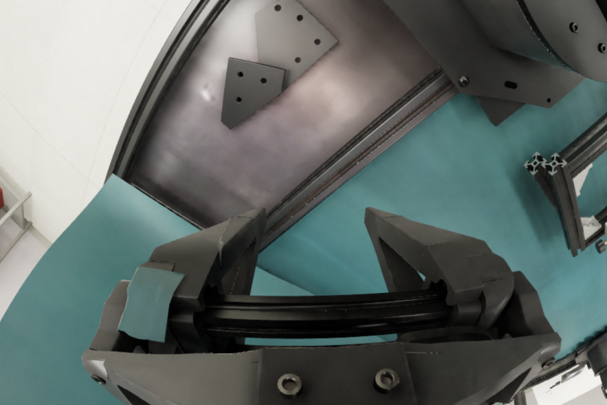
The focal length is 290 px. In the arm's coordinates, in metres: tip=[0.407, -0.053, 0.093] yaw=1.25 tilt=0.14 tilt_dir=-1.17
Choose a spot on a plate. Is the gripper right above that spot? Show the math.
Plate: at (247, 83)
Going straight down, the gripper lands at: (326, 139)
Gap right in the picture ≈ -0.062 m
Gap up in the picture ≈ 0.052 m
Picture right, in the arm's axes = (cos(yaw), sin(yaw)) = (cos(1.25), sin(1.25)) = (0.315, 0.949)
Picture up, in the arm's axes = (-sin(yaw), cos(yaw)) = (-0.949, 0.315)
Move = gap right × picture right + gap up × picture up = -0.062 × (0.315, 0.949) + 0.052 × (-0.949, 0.315) = (-0.069, -0.042) m
Target = tip + move = (0.407, -0.053) + (-0.069, -0.042) = (0.338, -0.095) m
Length of the move = √((-0.069)² + (-0.042)²) = 0.081 m
Lined up (within 0.02 m)? 0.081 ≥ 0.02, so no
